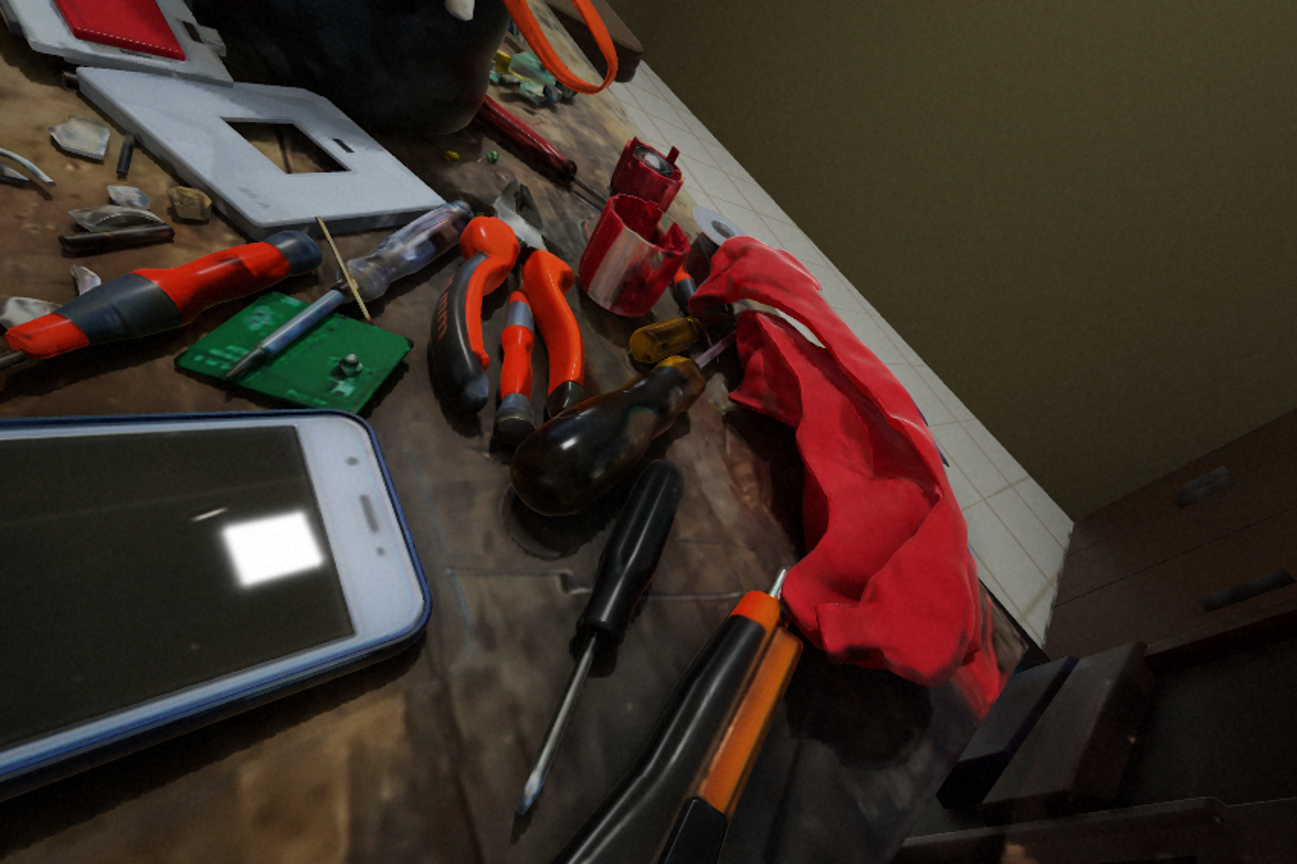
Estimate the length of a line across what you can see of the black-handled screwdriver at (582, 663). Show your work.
True size: about 11.9 cm
Endpoints: (520, 801), (674, 462)
Size in pixels = sqrt((674 - 520)^2 + (801 - 462)^2) = 372 px
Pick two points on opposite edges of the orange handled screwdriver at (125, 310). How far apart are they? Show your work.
True size: about 1.7 cm
Endpoints: (116, 277), (133, 338)
Size in pixels = sqrt((133 - 116)^2 + (338 - 277)^2) = 63 px
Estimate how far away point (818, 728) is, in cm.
19.2
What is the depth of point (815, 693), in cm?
20.1
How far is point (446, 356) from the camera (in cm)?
18.4
